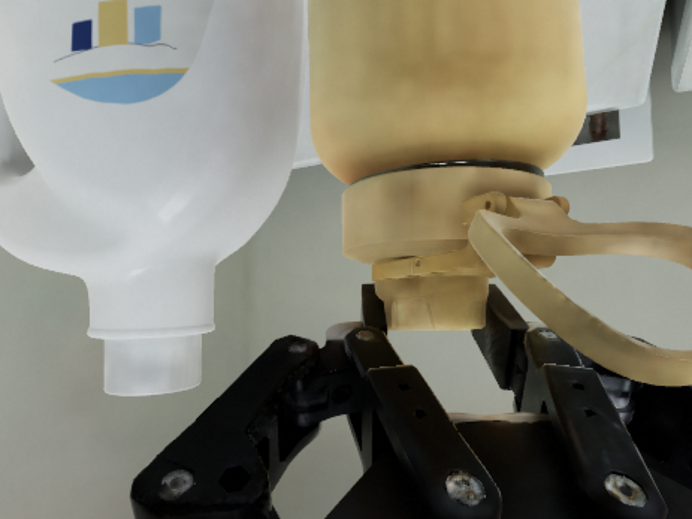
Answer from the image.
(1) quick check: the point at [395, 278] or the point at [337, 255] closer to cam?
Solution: the point at [395, 278]
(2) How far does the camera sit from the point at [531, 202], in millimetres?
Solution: about 113mm
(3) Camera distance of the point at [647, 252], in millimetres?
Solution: about 108mm
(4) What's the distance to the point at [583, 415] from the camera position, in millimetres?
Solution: about 87mm
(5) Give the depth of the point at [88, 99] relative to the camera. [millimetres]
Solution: about 190mm
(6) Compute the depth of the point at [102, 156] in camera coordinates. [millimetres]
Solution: about 189mm
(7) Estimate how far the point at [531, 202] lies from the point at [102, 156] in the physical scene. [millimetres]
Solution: about 169mm
